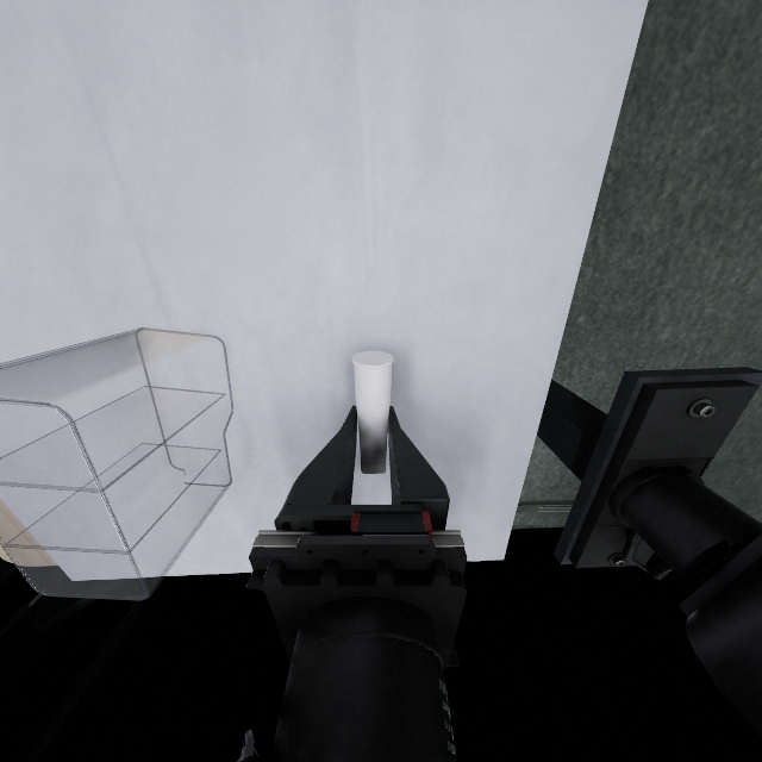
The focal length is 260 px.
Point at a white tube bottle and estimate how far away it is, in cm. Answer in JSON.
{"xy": [376, 379], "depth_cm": 14.9}
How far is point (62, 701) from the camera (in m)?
0.799
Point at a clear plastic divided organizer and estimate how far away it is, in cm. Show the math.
Pixel: (157, 430)
Edges: (116, 333), (116, 599)
Size in pixels = 599 − 333 = 266 px
True size ≈ 14.6 cm
Distance from the camera = focal length × true size / size in pixels = 260 × 14.6 / 266 = 14.3 cm
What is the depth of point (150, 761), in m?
0.644
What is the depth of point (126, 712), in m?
0.724
